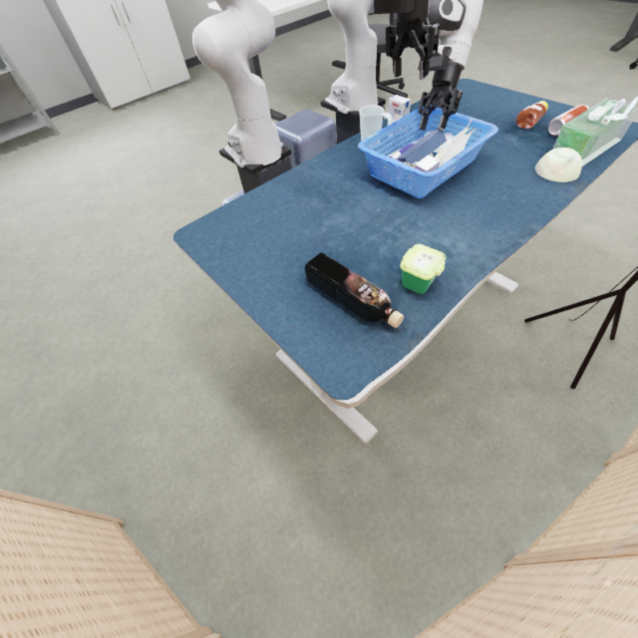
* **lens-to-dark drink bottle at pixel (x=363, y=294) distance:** 0.727 metres
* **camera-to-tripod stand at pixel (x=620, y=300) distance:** 1.211 metres
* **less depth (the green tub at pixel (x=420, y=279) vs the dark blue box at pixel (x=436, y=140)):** the green tub
